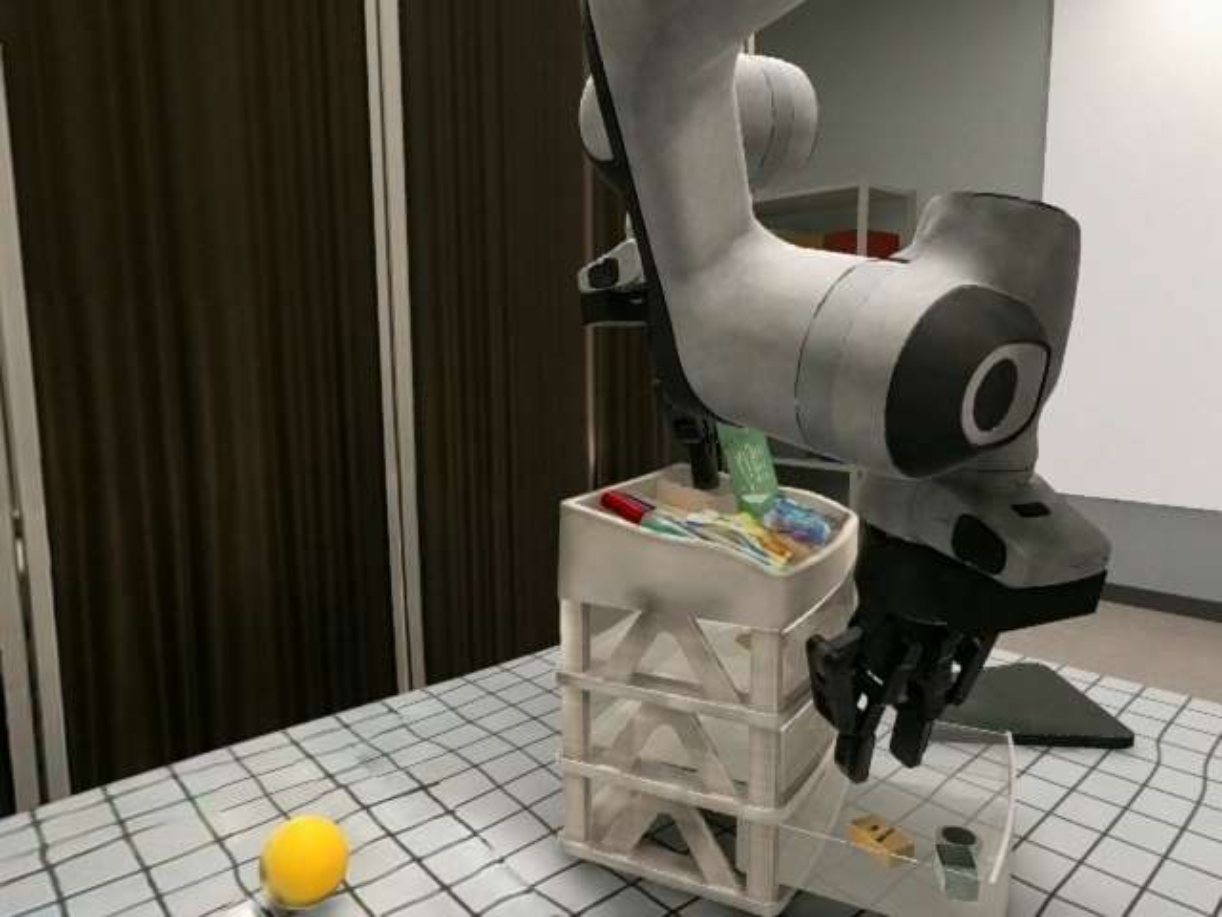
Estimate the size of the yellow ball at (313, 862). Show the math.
Physical size ≈ 5.2 cm
Edge pixels: (259, 862), (349, 862)
Apparent size = 349 - 259 = 90 px
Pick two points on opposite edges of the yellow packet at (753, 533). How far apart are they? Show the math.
Physical size ≈ 6.8 cm
Edge pixels: (697, 510), (792, 550)
Apparent size = √((792 - 697)² + (550 - 510)²) = 103 px
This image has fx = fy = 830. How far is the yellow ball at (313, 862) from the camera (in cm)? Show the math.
Distance from the camera = focal length × physical size / apparent size = 830 × 5.2 / 90 = 48.0 cm
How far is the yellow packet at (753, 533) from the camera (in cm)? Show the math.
Distance from the camera = focal length × physical size / apparent size = 830 × 6.8 / 103 = 54.8 cm
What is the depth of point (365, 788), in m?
0.657
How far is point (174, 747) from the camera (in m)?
0.970
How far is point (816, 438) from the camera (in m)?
0.384
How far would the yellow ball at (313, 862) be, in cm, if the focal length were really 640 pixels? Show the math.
Distance from the camera = focal length × physical size / apparent size = 640 × 5.2 / 90 = 37.0 cm
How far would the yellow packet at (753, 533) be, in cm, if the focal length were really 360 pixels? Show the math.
Distance from the camera = focal length × physical size / apparent size = 360 × 6.8 / 103 = 23.8 cm
